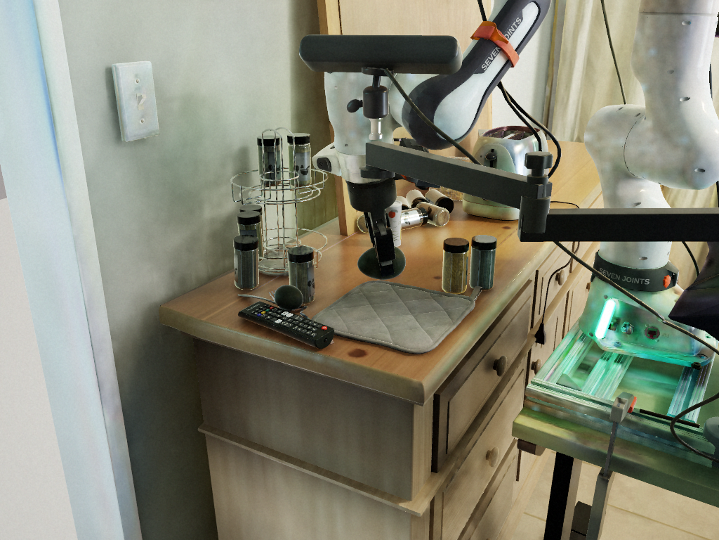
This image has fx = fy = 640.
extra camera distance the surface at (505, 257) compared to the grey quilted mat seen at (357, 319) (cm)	26.1
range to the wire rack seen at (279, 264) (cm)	123.4
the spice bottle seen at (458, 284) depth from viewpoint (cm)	110.7
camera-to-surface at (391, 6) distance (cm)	146.3
